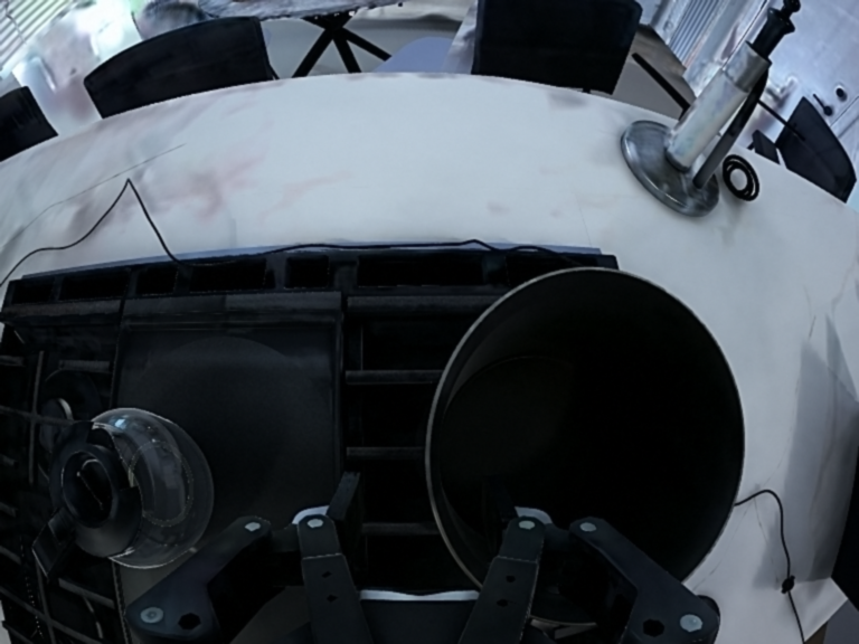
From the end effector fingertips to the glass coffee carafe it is 176 millimetres.
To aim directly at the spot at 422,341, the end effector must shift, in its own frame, up.
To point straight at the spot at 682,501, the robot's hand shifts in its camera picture down.
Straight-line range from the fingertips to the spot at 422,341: 207 millimetres.
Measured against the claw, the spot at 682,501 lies right.
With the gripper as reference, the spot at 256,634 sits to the left.
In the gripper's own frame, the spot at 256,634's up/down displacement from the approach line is 190 millimetres down.
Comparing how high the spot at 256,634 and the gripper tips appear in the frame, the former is lower.
